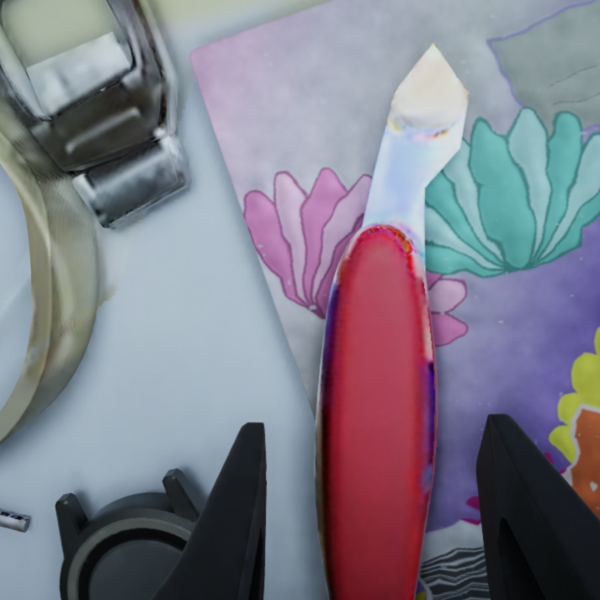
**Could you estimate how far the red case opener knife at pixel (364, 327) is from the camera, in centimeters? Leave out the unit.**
13.2

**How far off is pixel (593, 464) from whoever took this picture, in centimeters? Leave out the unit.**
14.3

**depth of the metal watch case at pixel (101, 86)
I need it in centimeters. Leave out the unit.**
14.7

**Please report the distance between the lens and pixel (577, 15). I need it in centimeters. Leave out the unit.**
12.8

